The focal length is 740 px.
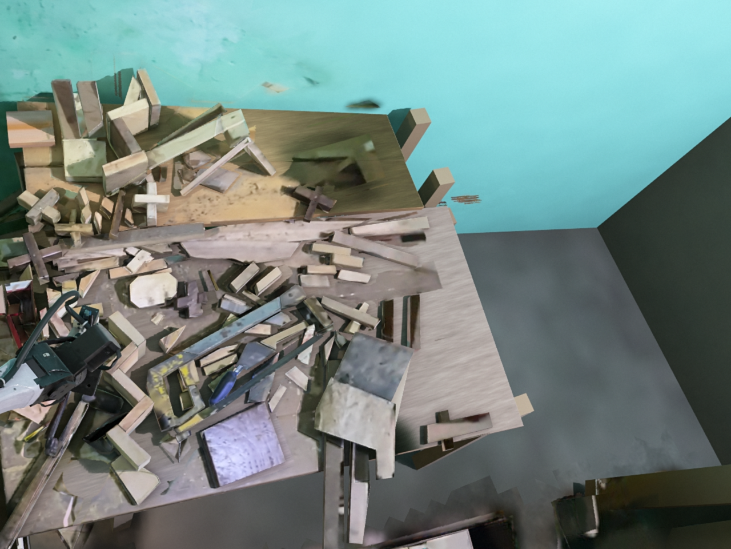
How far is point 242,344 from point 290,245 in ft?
0.839

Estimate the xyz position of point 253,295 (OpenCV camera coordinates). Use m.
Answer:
(-0.242, 0.045, 1.608)

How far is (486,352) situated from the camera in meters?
1.755

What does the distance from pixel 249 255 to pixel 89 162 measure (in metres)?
0.380

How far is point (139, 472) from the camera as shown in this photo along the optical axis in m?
1.399

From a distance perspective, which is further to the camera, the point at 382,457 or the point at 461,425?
the point at 461,425

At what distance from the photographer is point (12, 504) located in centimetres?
132.5

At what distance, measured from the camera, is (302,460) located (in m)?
1.523

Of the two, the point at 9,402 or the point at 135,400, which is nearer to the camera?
the point at 9,402

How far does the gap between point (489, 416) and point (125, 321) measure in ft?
2.666

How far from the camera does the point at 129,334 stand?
140.9cm

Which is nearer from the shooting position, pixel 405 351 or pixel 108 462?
pixel 108 462

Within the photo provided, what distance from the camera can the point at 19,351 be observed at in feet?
3.567

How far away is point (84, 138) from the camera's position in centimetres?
154.8

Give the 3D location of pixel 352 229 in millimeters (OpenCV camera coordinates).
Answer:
(-30, -106, 1743)

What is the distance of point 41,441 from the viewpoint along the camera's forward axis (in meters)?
1.376

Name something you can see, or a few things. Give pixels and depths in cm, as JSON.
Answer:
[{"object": "white wooden cross", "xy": [150, 207], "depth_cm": 151.6}, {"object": "pale octagonal block", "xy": [151, 286], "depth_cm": 153.0}]

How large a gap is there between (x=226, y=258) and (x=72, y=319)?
0.341 metres
